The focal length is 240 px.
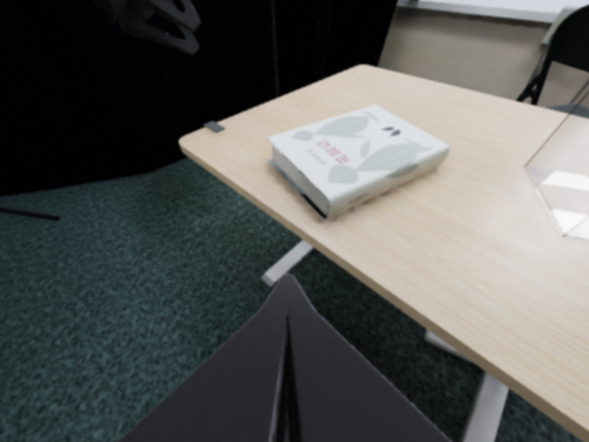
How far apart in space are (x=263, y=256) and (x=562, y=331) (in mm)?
884

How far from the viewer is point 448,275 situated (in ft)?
0.798

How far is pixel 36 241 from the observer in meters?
1.041

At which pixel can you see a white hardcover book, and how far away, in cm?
(330, 171), 29.4 cm

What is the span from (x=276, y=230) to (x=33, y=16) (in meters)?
1.182

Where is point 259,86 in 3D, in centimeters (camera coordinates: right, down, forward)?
(-23.0, -87.0, 155.5)

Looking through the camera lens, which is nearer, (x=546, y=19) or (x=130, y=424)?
(x=130, y=424)

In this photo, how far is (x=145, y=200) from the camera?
4.032 feet

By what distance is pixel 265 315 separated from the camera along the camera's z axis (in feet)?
0.200

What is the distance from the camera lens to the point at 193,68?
1.228 m

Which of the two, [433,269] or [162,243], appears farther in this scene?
[162,243]

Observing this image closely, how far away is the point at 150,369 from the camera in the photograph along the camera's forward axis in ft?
2.388

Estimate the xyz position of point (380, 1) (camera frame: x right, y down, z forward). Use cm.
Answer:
(42.9, -110.3, 122.7)

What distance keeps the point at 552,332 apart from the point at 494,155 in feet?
0.948

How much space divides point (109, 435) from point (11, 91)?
133.0cm

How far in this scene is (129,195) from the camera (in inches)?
49.43

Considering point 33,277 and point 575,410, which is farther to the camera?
point 33,277

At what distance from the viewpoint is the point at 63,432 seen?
0.625 metres
